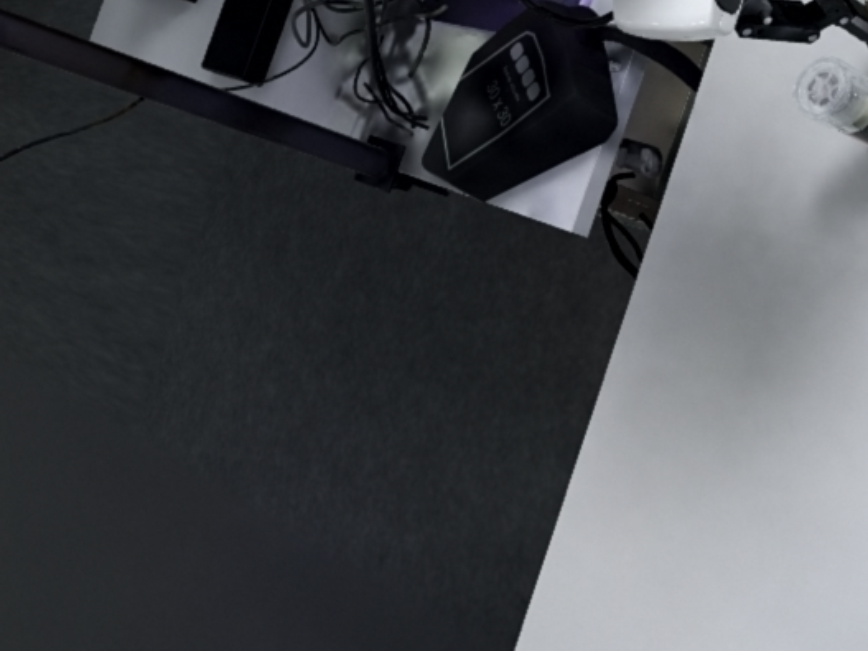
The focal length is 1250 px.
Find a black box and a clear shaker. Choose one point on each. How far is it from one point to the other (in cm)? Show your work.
Black box: pixel (488, 134), depth ≈ 119.2 cm
Clear shaker: pixel (837, 106), depth ≈ 87.0 cm
Offset in the image plane ≈ 25.3 cm
Depth offset = 119.2 - 87.0 = 32.2 cm
Total distance = √(offset in the image plane² + depth offset²) = √(25.3² + 32.2²) = 41.0 cm
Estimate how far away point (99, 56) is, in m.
1.157
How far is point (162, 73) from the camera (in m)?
1.205
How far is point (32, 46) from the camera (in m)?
1.114
